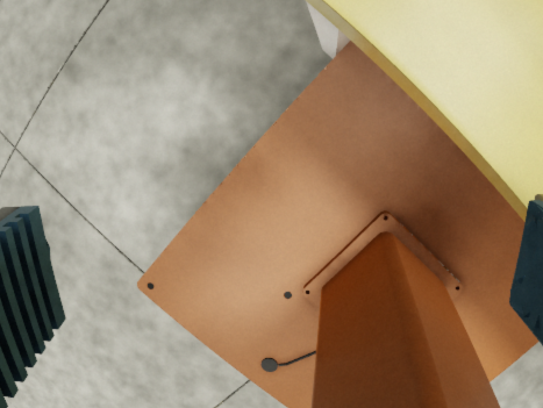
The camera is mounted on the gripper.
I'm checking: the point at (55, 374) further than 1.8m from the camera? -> no
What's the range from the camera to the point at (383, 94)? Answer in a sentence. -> In camera coordinates, the point at (383, 94) has a depth of 0.567m.
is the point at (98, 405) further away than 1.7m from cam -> no
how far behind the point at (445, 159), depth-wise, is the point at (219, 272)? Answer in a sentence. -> The point at (219, 272) sits deeper in the scene than the point at (445, 159), by 0.094m.
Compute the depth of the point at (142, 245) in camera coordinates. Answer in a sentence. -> From where the picture was taken, the point at (142, 245) is about 0.963m away.
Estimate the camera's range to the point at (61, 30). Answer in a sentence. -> The z-distance from the camera to the point at (61, 30) is 0.854m.
